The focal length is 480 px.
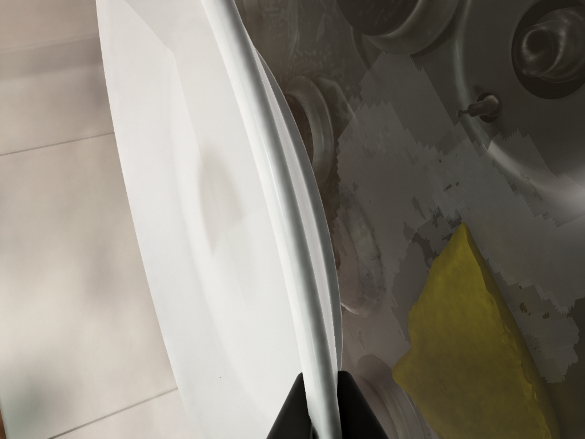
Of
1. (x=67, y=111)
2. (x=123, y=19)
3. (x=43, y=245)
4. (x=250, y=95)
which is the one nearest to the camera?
(x=250, y=95)

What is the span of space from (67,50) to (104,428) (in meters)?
0.486

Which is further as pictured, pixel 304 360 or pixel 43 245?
pixel 43 245

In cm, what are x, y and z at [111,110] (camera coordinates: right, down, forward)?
(-9.8, -5.9, 26.0)

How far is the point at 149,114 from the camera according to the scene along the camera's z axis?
0.240 m

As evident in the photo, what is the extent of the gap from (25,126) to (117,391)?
0.345 metres

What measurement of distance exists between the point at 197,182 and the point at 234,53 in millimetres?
142

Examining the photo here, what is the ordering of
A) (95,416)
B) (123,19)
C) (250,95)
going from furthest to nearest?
(95,416), (123,19), (250,95)

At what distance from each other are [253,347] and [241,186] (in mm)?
68

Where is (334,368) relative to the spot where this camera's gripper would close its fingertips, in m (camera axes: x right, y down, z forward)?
(0.001, -0.010, -0.016)

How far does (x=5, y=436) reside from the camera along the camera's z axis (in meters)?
0.480

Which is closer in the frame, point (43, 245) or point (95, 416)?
point (95, 416)

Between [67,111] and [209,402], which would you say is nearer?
[209,402]

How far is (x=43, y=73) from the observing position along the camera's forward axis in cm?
63.1

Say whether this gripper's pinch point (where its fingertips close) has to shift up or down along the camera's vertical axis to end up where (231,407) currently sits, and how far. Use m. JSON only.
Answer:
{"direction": "down", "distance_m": 0.048}

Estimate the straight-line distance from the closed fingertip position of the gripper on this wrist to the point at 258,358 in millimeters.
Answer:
80

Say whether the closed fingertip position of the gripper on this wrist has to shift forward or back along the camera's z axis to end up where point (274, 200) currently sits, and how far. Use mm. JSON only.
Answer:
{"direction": "back", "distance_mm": 38}

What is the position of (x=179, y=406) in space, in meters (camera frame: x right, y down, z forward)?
(-0.124, 0.206, 0.527)

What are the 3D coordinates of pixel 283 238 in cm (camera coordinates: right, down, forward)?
(-0.1, 0.3, 7.0)

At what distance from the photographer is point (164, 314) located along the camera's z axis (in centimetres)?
27.5

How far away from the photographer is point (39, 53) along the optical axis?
64.1 centimetres

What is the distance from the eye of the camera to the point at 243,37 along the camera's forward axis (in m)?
0.072

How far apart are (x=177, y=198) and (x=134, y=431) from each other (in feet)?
1.189

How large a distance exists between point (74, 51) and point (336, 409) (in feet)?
2.314

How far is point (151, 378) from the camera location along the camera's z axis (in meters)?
0.531

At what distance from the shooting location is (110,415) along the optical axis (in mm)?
508

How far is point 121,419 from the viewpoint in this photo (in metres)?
0.510
